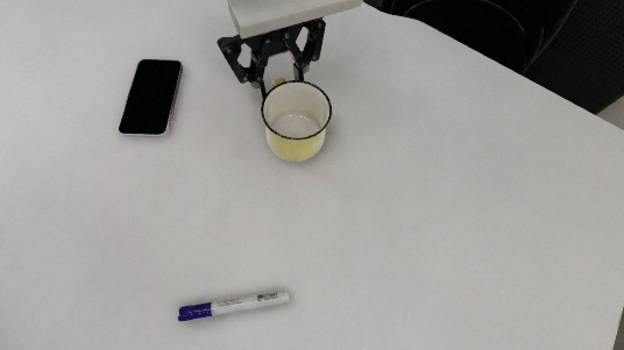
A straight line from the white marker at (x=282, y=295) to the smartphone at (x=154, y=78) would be 39.6 centimeters long.
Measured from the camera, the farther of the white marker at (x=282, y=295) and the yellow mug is the yellow mug.
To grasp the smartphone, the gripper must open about 7.9 centimeters.
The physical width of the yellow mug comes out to 9.2 centimeters.
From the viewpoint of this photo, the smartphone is 58.2 centimeters away.
